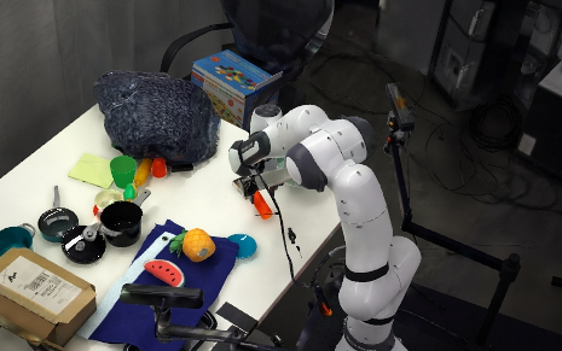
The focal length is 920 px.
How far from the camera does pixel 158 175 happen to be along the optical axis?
2.782m

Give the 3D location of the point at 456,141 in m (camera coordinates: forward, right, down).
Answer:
(4.196, 0.801, -0.155)

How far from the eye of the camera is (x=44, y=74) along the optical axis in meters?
3.117

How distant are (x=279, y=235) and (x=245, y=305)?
0.901 ft

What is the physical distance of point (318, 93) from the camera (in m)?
4.359

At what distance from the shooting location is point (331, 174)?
202.8 centimetres

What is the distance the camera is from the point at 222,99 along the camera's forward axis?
3416mm

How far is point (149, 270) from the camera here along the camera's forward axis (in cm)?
249.4

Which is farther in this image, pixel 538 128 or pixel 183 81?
pixel 538 128

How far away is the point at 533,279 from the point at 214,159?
151.1 centimetres

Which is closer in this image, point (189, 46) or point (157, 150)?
point (157, 150)

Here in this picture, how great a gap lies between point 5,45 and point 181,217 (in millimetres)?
803

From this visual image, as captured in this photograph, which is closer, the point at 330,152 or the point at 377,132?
the point at 330,152

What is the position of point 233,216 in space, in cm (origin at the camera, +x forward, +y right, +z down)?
(271.2, -13.9, 12.1)

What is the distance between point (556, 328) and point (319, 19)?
4.839 ft

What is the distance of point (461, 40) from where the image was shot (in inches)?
162.04

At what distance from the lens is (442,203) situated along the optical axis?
3.908 m
